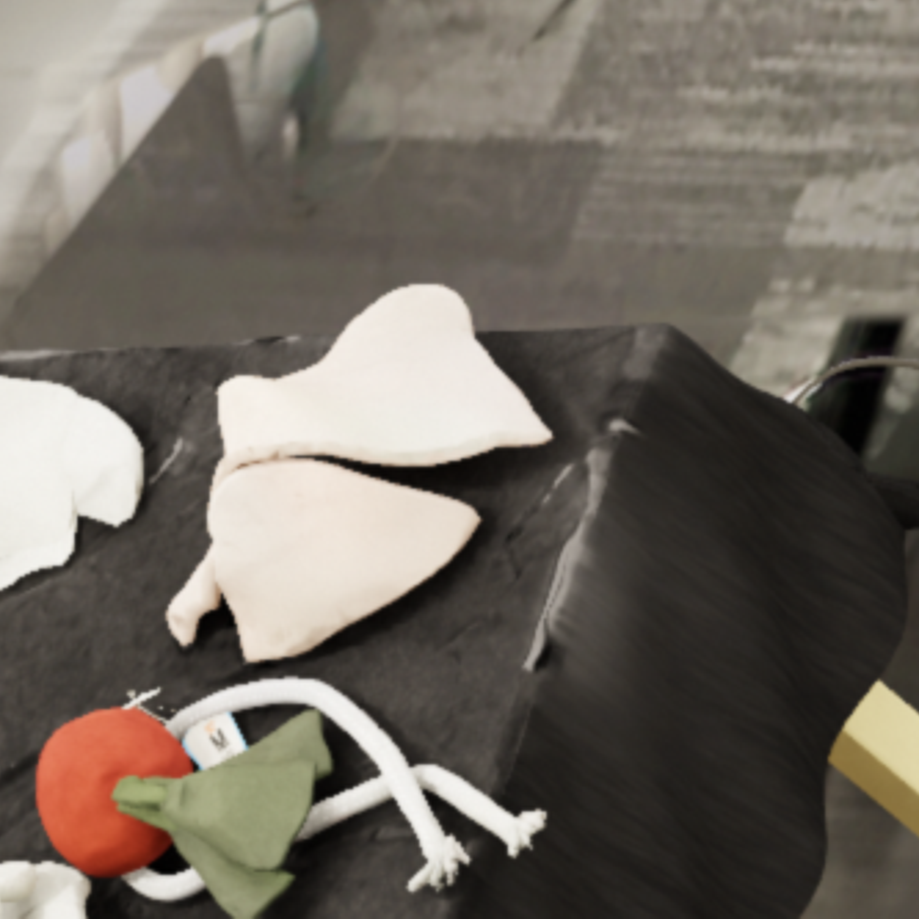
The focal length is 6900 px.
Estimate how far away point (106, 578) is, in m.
3.811
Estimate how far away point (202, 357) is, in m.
3.861
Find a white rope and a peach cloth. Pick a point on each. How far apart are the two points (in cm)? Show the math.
White rope: pixel (440, 867), depth ≈ 348.7 cm
Peach cloth: pixel (318, 525), depth ≈ 361.9 cm
Offset in the image plane ≈ 17.4 cm
Depth offset = 361.9 - 348.7 = 13.2 cm
Distance = √(offset in the image plane² + depth offset²) = √(17.4² + 13.2²) = 21.8 cm
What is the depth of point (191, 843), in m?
3.590
